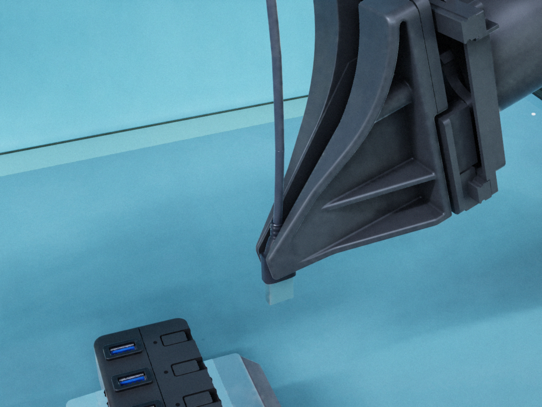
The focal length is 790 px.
**Could you estimate how far the spot at (x=445, y=342) is from the camera (cm)? Digits only.**
45.6

**how far behind the black usb cable at (x=276, y=85), depth-wise, is the spot at (x=123, y=119) (cm)? Digits only.**
36.4

**What distance is there between the black usb cable at (x=276, y=85) and the spot at (x=162, y=174) (cm)? Digits only.**
32.6

**How far is the spot at (x=291, y=378) beyond the spot at (x=104, y=386) as seen from the camera (cm)? Digits only.**
7.6

